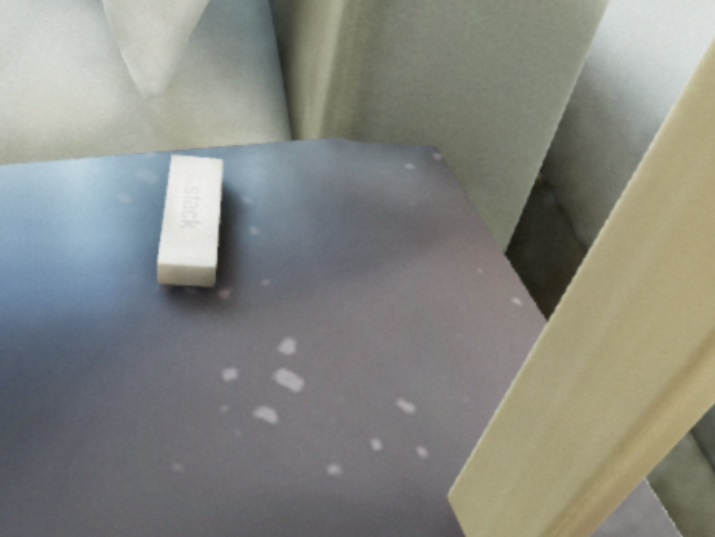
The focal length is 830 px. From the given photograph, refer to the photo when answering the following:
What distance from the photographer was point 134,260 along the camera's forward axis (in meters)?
0.394

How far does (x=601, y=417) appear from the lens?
0.743ft

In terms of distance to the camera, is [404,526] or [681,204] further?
[404,526]

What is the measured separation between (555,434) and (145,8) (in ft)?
1.134

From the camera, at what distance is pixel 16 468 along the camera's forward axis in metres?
0.315

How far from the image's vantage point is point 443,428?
357mm

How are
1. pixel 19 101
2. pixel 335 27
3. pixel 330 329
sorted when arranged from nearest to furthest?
1. pixel 330 329
2. pixel 335 27
3. pixel 19 101

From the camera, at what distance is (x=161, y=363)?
0.357 meters

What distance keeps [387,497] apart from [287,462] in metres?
0.042

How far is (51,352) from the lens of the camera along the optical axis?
1.154ft

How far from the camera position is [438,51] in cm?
44.6

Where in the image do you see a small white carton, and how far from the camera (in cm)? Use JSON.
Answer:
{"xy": [187, 193], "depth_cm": 41.0}

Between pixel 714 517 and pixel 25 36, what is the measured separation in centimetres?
53.9

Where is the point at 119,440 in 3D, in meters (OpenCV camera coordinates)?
(-0.092, 0.067, 0.329)

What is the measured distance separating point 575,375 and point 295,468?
0.458ft

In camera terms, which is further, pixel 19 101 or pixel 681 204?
pixel 19 101

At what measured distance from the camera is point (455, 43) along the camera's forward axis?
44.4cm

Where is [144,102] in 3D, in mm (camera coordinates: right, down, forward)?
(-137, -106, 540)
